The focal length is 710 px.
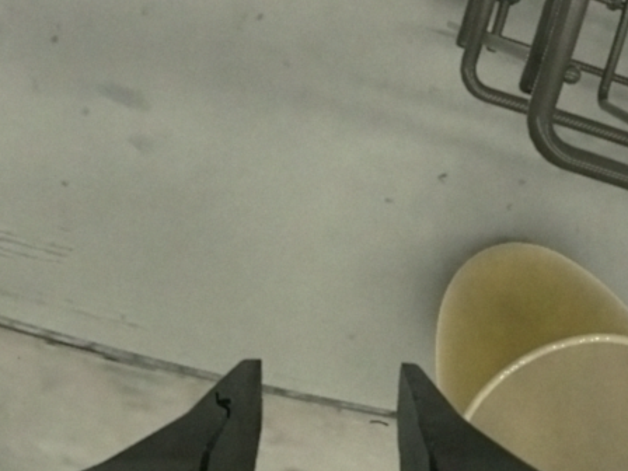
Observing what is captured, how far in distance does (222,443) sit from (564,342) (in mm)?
129

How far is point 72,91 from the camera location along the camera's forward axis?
27.5cm

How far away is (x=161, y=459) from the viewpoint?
0.280 ft

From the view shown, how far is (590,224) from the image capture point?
290 millimetres

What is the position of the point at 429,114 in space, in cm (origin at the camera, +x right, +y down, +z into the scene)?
(4.6, -4.8, 27.5)

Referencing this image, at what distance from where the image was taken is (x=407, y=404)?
0.125 m

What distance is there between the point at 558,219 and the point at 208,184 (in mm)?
148

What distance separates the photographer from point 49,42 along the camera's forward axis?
0.268 meters

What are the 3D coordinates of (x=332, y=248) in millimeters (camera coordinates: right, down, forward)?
(8, 6, 297)

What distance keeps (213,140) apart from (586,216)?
0.525 feet

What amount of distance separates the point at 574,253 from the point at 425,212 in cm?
7.0

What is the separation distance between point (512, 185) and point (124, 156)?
0.527 ft

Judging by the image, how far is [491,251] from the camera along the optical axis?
0.280 m

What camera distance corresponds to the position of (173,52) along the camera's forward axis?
268 mm

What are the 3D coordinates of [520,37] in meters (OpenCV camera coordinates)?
(0.081, -0.077, 0.262)

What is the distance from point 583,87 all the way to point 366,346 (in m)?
0.146

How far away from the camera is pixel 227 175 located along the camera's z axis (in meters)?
0.286

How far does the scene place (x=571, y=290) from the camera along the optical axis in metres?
0.223
